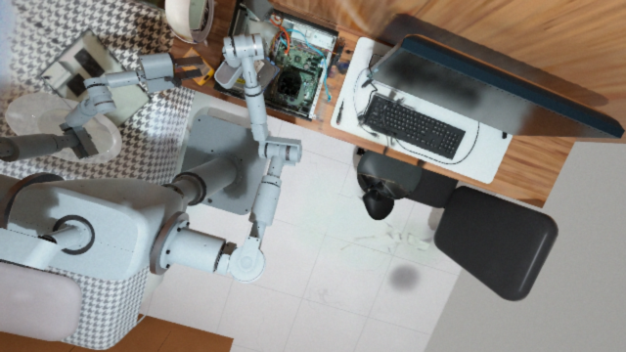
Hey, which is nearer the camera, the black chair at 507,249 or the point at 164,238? the point at 164,238
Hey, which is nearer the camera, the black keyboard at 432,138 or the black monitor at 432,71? the black monitor
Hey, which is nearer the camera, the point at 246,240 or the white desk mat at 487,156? the point at 246,240
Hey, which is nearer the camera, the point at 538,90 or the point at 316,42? the point at 538,90
